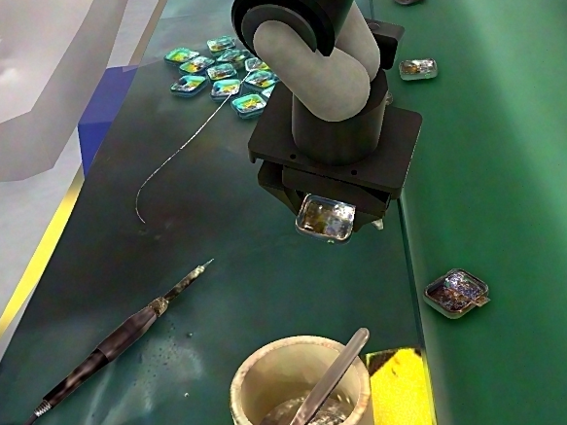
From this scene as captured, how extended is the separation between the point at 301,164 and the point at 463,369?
193 millimetres

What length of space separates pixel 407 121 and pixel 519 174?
10.25 inches

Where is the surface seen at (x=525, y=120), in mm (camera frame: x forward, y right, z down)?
(764, 255, -97)

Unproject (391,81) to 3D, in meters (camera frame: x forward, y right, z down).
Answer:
(0.872, 0.130, -0.158)

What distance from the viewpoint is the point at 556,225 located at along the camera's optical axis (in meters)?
0.626

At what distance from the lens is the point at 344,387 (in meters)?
0.485

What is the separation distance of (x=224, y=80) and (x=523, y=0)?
438mm

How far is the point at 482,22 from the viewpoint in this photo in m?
0.967

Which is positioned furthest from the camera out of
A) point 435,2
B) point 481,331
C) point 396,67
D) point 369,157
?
point 435,2

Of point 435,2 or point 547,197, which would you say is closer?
point 547,197

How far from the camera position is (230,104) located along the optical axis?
2.819ft

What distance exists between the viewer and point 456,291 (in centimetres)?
56.8

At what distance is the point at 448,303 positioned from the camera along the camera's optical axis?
56.1cm

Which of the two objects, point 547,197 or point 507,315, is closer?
point 507,315

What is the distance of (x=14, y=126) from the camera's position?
6.865ft

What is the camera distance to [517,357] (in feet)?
1.702

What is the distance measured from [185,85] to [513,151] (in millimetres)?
416
